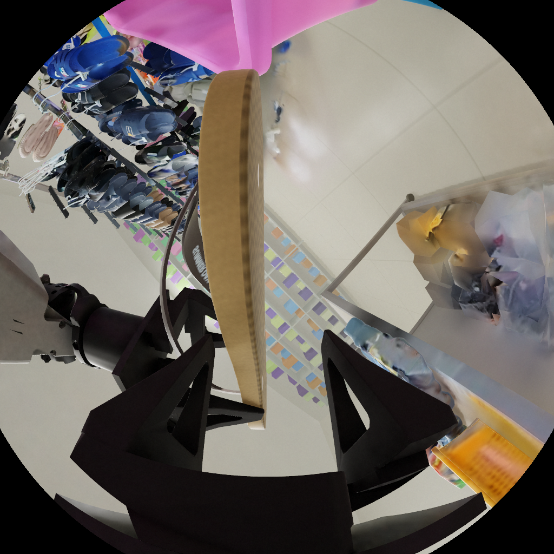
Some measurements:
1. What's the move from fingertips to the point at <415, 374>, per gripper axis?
23.5 cm right, 19.1 cm down, 8.1 cm forward
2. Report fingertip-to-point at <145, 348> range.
10.3 cm
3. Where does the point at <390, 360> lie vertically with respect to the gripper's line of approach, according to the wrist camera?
20.3 cm down
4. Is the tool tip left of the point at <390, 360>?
yep
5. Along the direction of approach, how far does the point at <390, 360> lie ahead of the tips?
13.1 cm
